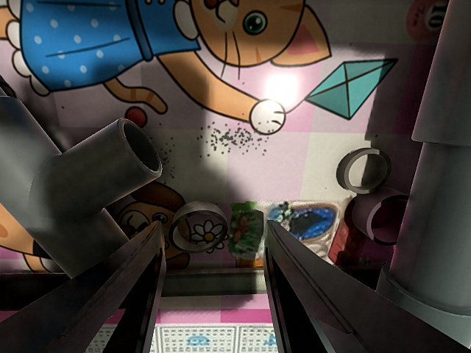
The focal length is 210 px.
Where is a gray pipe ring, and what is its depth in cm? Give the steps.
Location: (183, 243)
Edge pixels: (170, 227), (228, 227)
Size in pixels = 228 - 170 = 58 px
Physical size ≈ 2.8 cm
Distance = focal length * physical size / size in pixels = 210 * 2.8 / 58 = 10.1 cm
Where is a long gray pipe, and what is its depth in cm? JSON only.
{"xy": [62, 190], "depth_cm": 7.4}
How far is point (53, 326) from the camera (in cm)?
4.1
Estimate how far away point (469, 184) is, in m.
0.069
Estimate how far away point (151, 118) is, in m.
0.093
